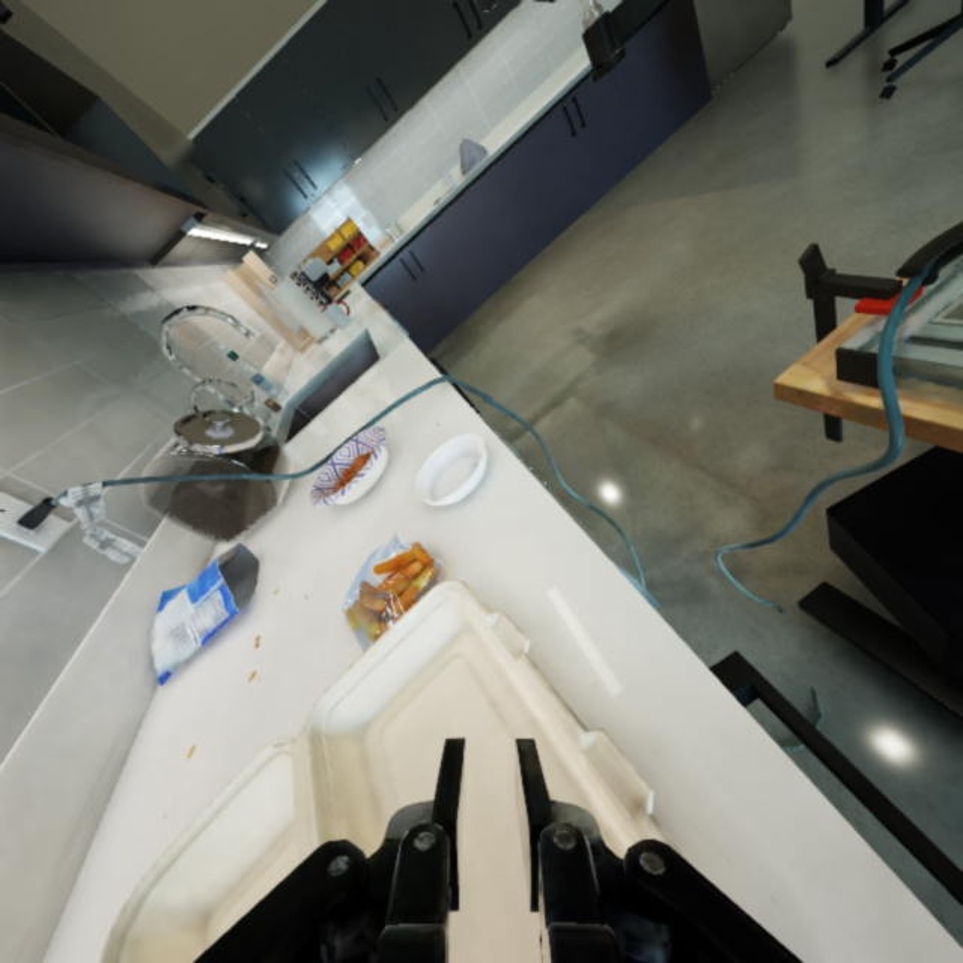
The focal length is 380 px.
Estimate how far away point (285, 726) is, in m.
0.332
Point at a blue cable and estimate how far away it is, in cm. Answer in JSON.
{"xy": [85, 509], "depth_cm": 54.0}
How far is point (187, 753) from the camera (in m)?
0.394
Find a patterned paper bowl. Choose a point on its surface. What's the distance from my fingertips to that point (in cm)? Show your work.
Where the fingertips would meet: at (489, 767), depth ≈ 13.4 cm
Patterned paper bowl: at (367, 465), depth ≈ 49.6 cm
Ahead = object depth - fingertip depth = 49.6 - 13.4 = 36.2 cm
Right of the fingertips ≈ -15.1 cm
Down from the fingertips ≈ -12.2 cm
Distance = √(ahead² + right² + down²) = √(36.2² + (-15.1)² + (-12.2)²) = 41.1 cm
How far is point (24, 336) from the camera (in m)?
0.791
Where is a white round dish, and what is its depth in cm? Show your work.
Position in the image: (458, 479)
Edges: (421, 502), (482, 441)
Apparent size = √((482 - 421)² + (502 - 441)²) = 86 px
Real size ≈ 9.1 cm
Distance = focal length × real size / apparent size = 380 × 9.1 / 86 = 40.2 cm
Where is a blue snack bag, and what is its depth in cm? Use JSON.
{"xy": [230, 580], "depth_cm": 60.4}
